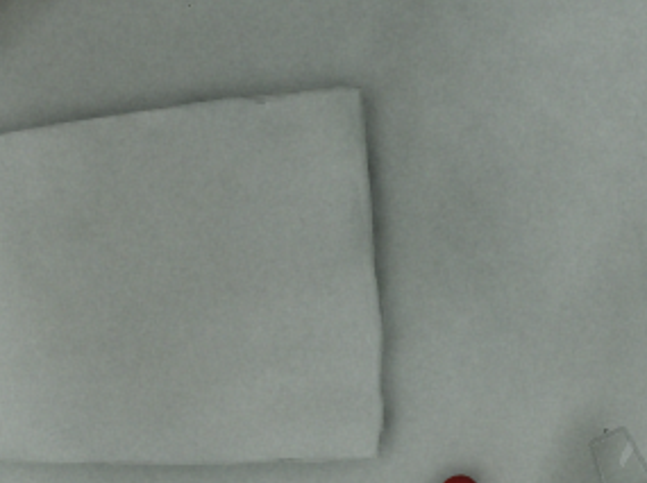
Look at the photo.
As the crow flies, point (162, 343) to the white towel seen at (5, 280) is 0.067 meters.
In camera coordinates, the white towel seen at (5, 280) has a depth of 0.266 meters.
Judging by eye, point (194, 286) is 0.258 meters from the camera.
Point (162, 343) is at a depth of 0.268 meters.
A straight line from point (284, 60) to point (94, 112) would be 0.069 meters long.
In camera coordinates, point (94, 112) has a depth of 0.243 meters.
